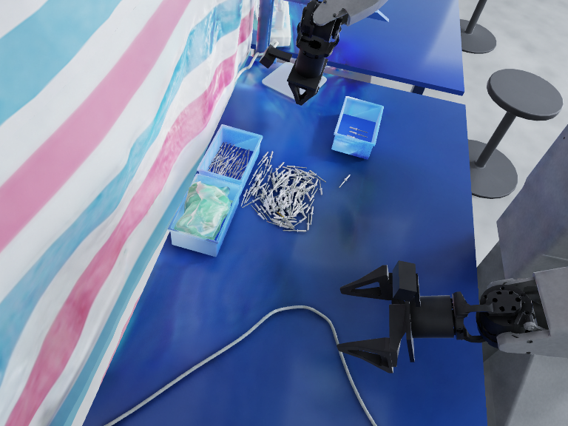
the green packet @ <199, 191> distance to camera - 34.9 inches
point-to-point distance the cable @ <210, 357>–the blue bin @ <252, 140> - 19.2 inches
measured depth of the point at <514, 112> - 71.7 inches
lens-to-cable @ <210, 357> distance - 29.5 inches
